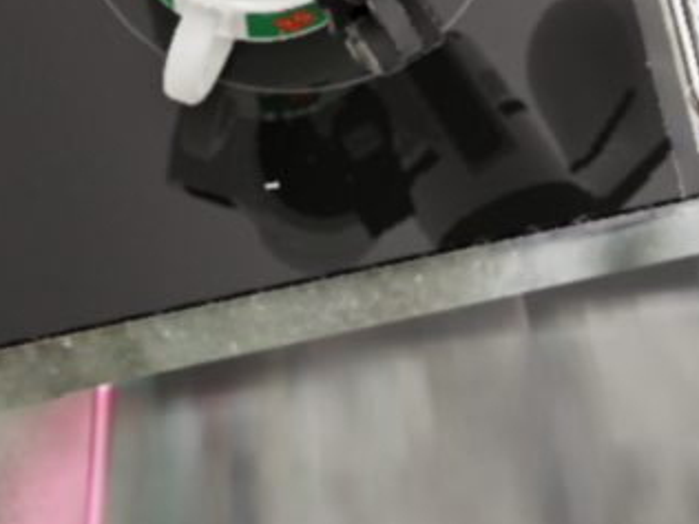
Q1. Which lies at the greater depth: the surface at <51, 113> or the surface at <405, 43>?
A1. the surface at <51, 113>

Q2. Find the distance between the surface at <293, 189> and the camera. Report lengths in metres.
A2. about 0.984 m

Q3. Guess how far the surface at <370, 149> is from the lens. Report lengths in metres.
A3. about 0.988 m

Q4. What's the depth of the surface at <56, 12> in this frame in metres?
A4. about 0.999 m

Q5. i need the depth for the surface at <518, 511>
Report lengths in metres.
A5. about 0.965 m

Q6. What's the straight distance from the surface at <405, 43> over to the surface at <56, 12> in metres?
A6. about 0.239 m

